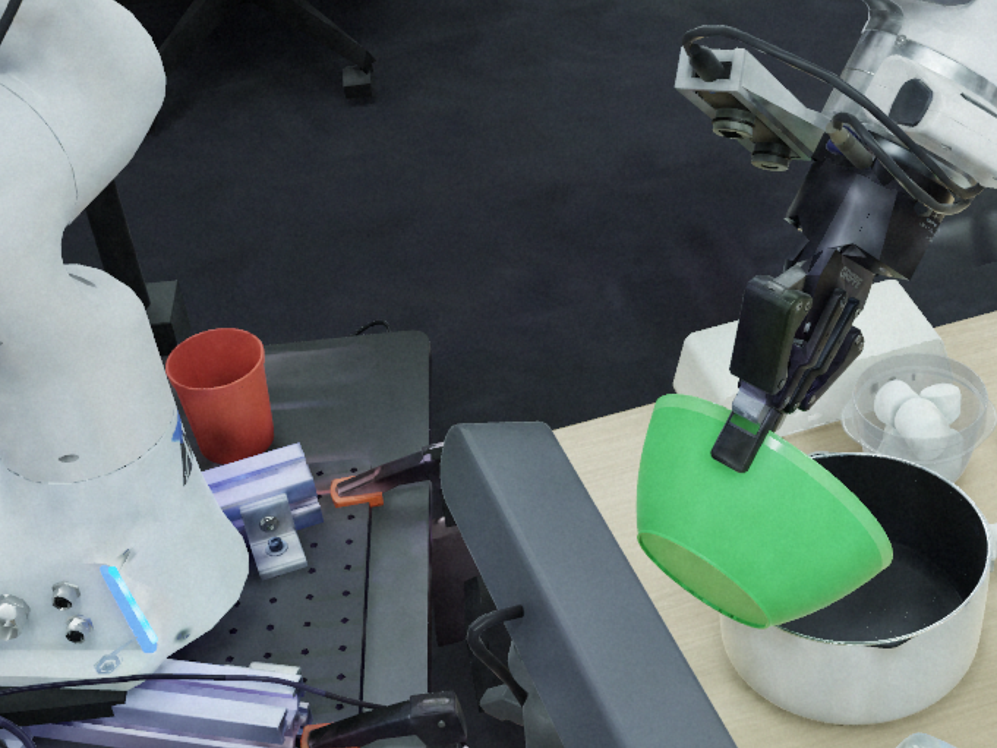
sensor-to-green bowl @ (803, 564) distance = 0.95 m
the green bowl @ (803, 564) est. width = 0.14 m
